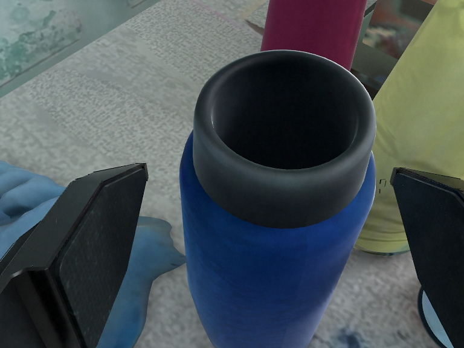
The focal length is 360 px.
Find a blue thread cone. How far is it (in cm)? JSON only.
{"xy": [281, 148], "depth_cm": 10.4}
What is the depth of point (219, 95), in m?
0.07
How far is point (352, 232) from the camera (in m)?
0.07
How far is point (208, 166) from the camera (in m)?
0.07
